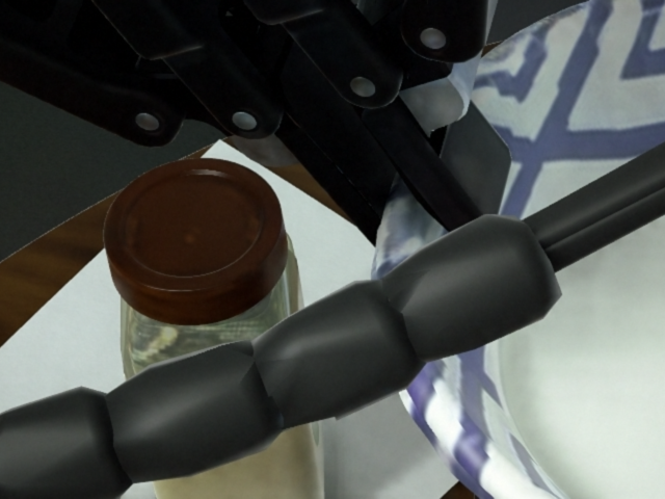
> What's the depth of point <22, 200> in this frame? Use centimetres. Roughly is fine. Say it as you would aloud.
one hundred sixty-two centimetres
> Point <158, 298> and point <148, 32>: which one is nearer to the camera?
point <148, 32>
> Give the depth of point <449, 103> relative to the camera. Use centimetres. Roughly is fine. Say it as you would aloud.
forty-one centimetres
> What's the straight distance from point <22, 200> over to point <340, 457>? Use centimetres. Roughly is fine. Say it as you would aloud.
one hundred one centimetres
> how far point <158, 298> from point <281, 213>
Use centimetres. Roughly is fine. Say it as you would aloud.
four centimetres
> Can you tell how far point <281, 213> is from the camera? Use centimetres. Roughly is fine. Say it as you would aloud.
fifty-six centimetres
